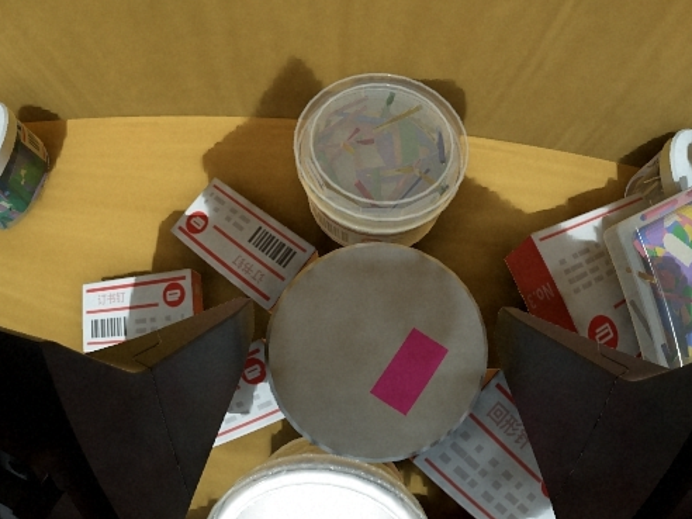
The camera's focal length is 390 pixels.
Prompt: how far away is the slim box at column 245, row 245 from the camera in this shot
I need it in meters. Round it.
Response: 0.14 meters

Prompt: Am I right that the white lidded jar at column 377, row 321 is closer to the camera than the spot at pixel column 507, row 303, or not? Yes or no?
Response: yes

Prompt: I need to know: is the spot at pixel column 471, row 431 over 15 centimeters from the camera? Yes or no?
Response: no

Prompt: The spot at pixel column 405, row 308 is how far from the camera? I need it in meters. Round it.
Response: 0.10 meters

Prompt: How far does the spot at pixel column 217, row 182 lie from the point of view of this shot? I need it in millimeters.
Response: 143 millimeters

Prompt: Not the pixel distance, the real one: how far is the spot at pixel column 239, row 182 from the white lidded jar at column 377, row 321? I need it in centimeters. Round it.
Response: 9 centimeters

